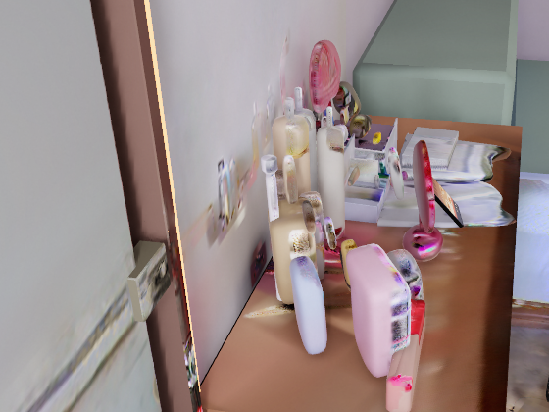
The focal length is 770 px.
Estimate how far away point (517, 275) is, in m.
2.393
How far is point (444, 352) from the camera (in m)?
1.414
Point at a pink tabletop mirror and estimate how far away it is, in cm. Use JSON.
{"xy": [420, 242], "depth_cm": 166.9}
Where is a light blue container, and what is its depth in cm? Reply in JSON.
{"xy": [313, 330], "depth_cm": 136.1}
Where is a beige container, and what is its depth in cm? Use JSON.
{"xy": [287, 231], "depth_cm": 139.7}
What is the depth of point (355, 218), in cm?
182.7
